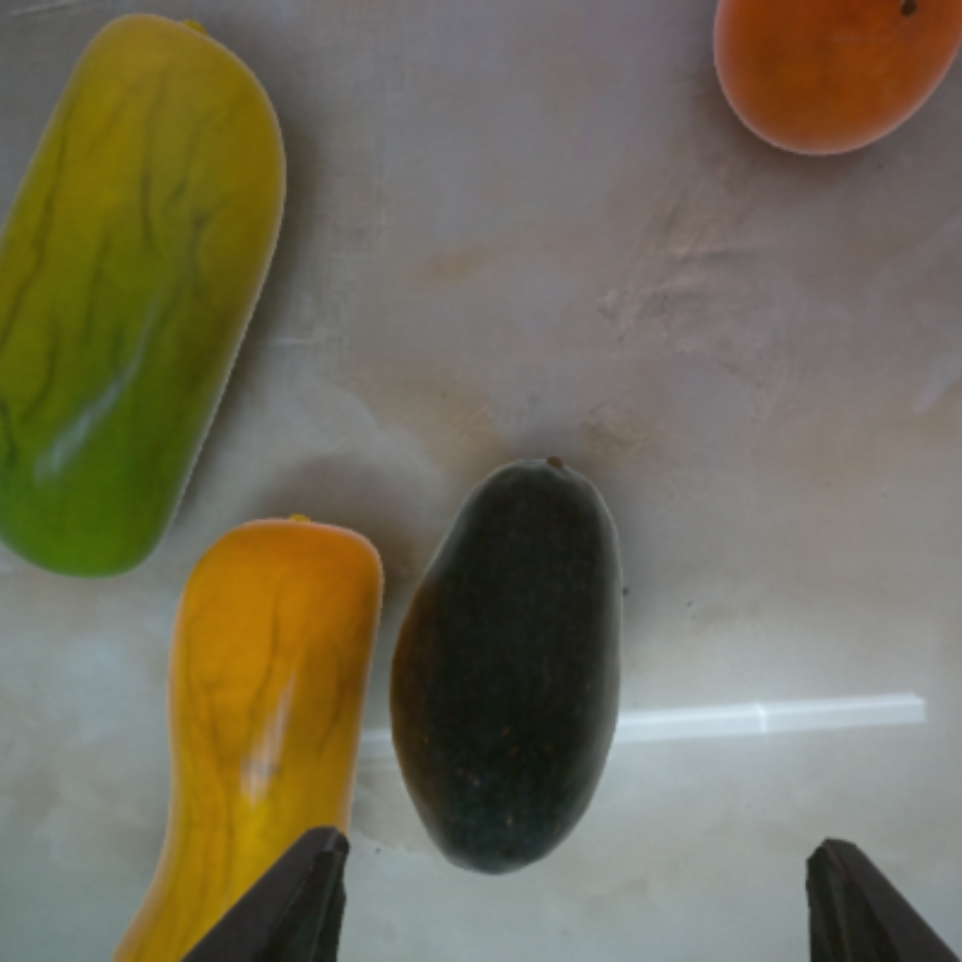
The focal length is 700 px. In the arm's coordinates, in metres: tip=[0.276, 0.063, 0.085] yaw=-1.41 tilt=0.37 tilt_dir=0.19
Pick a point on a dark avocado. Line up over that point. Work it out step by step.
Dark avocado: pixel (518, 691)
Where the gripper would land: (577, 726)
Offset right in the picture ≈ -0.011 m
Offset up in the picture ≈ 0.009 m
Picture right, in the arm's axes = (cos(yaw), sin(yaw)) = (cos(-1.41), sin(-1.41)) = (0.160, -0.987)
Picture up, in the arm's axes = (-sin(yaw), cos(yaw)) = (0.987, 0.160)
Move = offset right × picture right + offset up × picture up = -0.011 × (0.160, -0.987) + 0.009 × (0.987, 0.160) = (0.007, 0.012) m
New position = tip + move = (0.276, 0.063) + (0.007, 0.012) = (0.283, 0.075) m
Distance to move = √(0.007² + 0.012²) = 0.014 m
Lined up to begin with (within 0.02 m)? 0.014 < 0.02, so yes
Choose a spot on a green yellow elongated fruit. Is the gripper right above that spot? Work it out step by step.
Green yellow elongated fruit: pixel (104, 472)
Where the gripper would land: (577, 726)
Offset right in the picture ≈ -0.101 m
Offset up in the picture ≈ 0.047 m
Picture right, in the arm's axes = (cos(yaw), sin(yaw)) = (cos(-1.41), sin(-1.41)) = (0.160, -0.987)
Picture up, in the arm's axes = (-sin(yaw), cos(yaw)) = (0.987, 0.160)
Move = offset right × picture right + offset up × picture up = -0.101 × (0.160, -0.987) + 0.047 × (0.987, 0.160) = (0.030, 0.107) m
New position = tip + move = (0.276, 0.063) + (0.030, 0.107) = (0.306, 0.170) m
Distance to move = √(0.030² + 0.107²) = 0.111 m
Lined up (within 0.02 m)? 0.111 ≥ 0.02, so no
